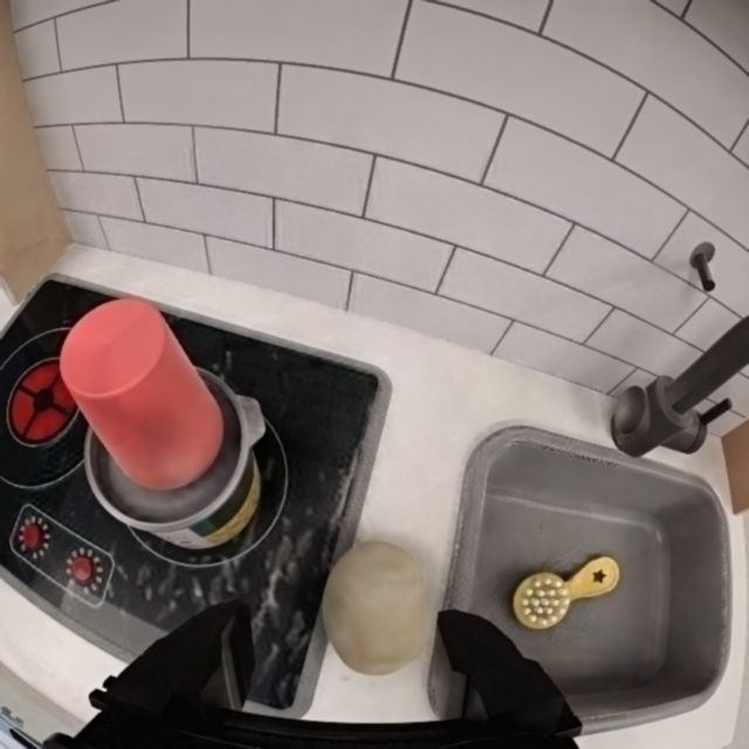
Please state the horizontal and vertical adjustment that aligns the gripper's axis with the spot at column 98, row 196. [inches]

It's 7.1 inches to the left and 8.3 inches up.

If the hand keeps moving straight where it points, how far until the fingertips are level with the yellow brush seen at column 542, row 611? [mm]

Approximately 116 millimetres.

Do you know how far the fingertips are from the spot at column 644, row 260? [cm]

The spot at column 644, row 260 is 21.2 centimetres away.

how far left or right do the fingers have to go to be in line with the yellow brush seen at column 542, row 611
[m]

Best guess: 0.117 metres to the right.

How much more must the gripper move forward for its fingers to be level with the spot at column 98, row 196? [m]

Around 0.083 metres forward.

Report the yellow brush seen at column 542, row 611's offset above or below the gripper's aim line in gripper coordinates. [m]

You'd move 0.061 metres down.

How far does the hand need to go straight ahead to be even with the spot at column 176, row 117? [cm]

About 3.3 centimetres.

